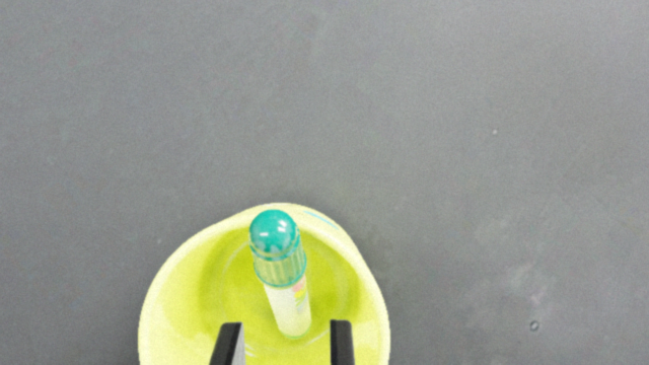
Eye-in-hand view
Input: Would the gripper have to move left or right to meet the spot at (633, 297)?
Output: Right.
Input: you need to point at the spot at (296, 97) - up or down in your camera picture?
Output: Up.
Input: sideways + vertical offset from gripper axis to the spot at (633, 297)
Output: Right by 17.2 cm, down by 5.1 cm.
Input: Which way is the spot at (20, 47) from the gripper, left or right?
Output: Left.
